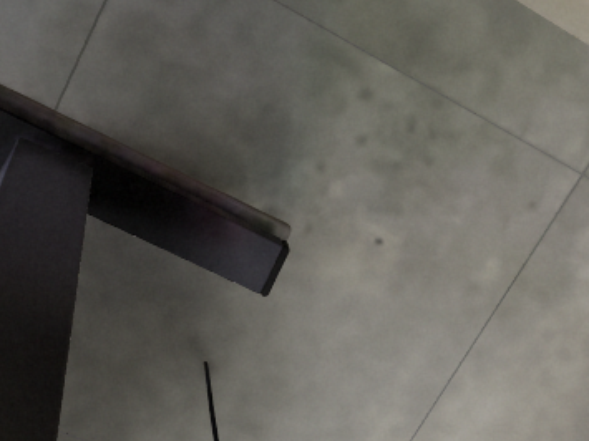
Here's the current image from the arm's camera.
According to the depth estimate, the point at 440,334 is 1.29 metres from the camera.
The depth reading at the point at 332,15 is 1.13 metres.
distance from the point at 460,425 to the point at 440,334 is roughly 0.15 metres
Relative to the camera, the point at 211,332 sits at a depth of 1.24 metres.
